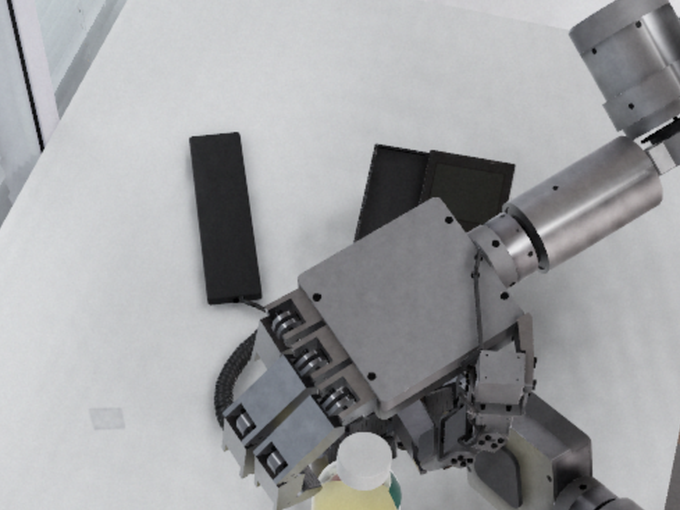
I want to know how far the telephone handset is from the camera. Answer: about 1.41 m
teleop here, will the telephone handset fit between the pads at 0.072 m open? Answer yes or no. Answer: yes
